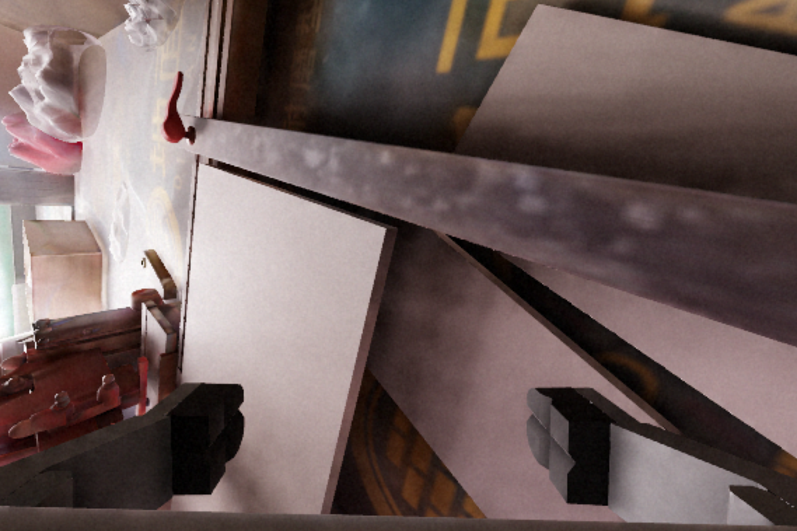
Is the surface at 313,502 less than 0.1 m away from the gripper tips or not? no
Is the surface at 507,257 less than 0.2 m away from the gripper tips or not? yes
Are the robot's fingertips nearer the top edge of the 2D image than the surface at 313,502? yes
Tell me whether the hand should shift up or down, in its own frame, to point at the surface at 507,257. up
